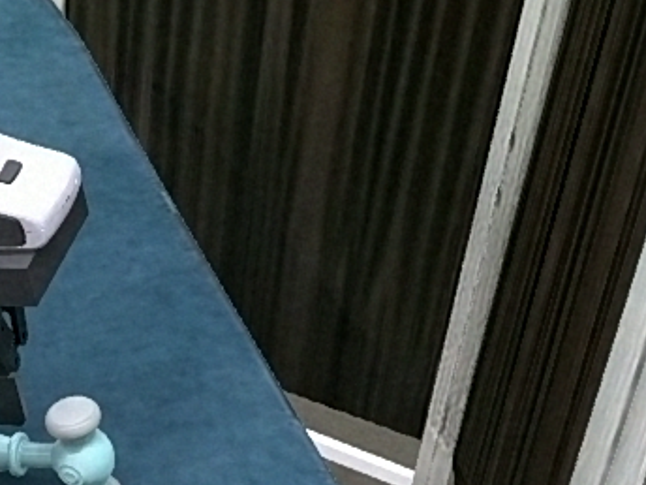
How far is it from pixel (299, 91) over to pixel (173, 354), in meters? No need to be exact.
Answer:
approximately 0.7 m
What's the camera's distance to the mint green toy hammer located at (92, 450), in meters? No need to be exact.
Answer:
approximately 1.0 m
Depth difference? pixel (299, 91) vs. pixel (173, 354). (Unit: meters) No need to be exact.
Answer:
approximately 0.6 m
Please identify which of pixel (485, 156) and pixel (115, 111) is nearest the camera.
Answer:
pixel (115, 111)
